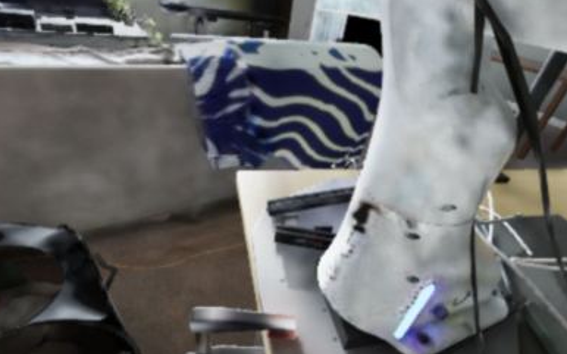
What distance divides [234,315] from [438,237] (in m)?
0.220

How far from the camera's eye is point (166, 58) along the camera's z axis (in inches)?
41.32

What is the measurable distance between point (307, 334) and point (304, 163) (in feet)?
4.049

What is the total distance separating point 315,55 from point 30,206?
1.195 metres

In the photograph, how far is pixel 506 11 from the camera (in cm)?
17.6

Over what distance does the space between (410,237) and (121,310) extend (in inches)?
46.82

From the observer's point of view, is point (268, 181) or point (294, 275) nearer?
point (294, 275)

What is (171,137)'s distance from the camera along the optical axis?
1176mm

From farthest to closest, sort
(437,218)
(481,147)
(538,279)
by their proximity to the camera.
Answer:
(538,279)
(437,218)
(481,147)

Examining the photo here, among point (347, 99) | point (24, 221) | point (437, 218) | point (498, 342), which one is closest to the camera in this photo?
point (437, 218)

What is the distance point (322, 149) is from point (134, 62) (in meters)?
0.894

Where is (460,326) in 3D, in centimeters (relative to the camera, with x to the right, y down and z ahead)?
(19.0, 16.0, 32.5)

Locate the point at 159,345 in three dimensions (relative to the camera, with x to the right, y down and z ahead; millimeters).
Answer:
(-412, 568, 1043)

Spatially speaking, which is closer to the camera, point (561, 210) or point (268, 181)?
point (268, 181)

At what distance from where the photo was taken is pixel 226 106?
3.803 ft

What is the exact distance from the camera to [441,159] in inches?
8.93

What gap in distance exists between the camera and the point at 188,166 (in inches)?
51.78

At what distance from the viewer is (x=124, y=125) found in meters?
1.055

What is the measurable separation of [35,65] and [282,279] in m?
0.889

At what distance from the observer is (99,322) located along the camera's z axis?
564 millimetres

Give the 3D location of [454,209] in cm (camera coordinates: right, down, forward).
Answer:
(14.0, 2.7, 25.1)

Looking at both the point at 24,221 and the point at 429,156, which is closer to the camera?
the point at 429,156

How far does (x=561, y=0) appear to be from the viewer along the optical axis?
147 millimetres
